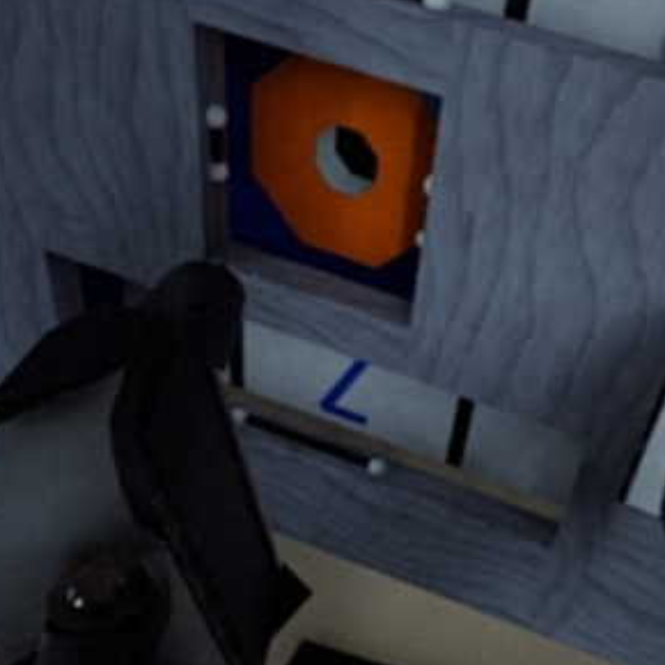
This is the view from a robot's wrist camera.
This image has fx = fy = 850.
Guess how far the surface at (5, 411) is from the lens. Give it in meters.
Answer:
0.090m
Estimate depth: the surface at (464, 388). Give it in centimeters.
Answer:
16.1cm
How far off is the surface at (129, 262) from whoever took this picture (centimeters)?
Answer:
18.4cm
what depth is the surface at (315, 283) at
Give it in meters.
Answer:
0.170m
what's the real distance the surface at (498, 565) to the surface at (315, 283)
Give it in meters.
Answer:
0.073m
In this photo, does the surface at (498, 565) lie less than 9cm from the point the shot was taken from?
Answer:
no
